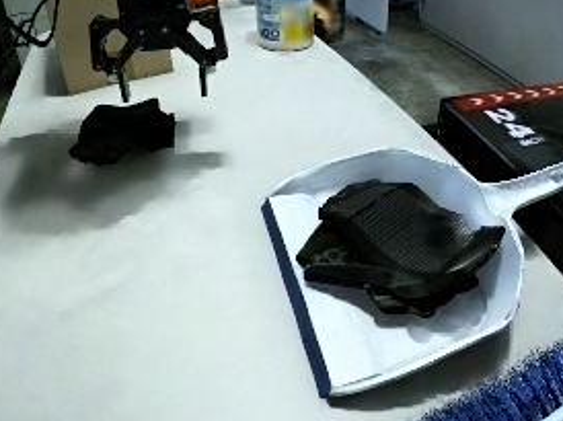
### Range to the wipes canister at pixel x=282, y=11? Roughly is fine. Write numbers in words.
Seventy-six centimetres

### Work out how far the black fingerless glove at pixel x=428, y=261 is from the camera's viewpoint. Roughly is fine. Write numbers in words.
Thirty-nine centimetres

### How much farther away does the point at x=64, y=97 sit than the point at x=245, y=150? Roughly is fine. Write numbers in words.
Fourteen centimetres

### Tell me the distance from the viewpoint to the point at x=114, y=136. Roughly is fine. Write numbers in words.
Fifty-seven centimetres

### What's the z-distance of the point at x=74, y=393 from the camera? Roughly is fine. Write numbers in words.
Thirty-two centimetres

### Can you measure the black fingerless glove at pixel x=428, y=261 to the wipes canister at pixel x=282, y=11? Roughly is fine. Write numbers in words.
Fifty-five centimetres

### Determine whether the point at x=118, y=325 is positioned farther from the camera than the point at x=331, y=407.
Yes

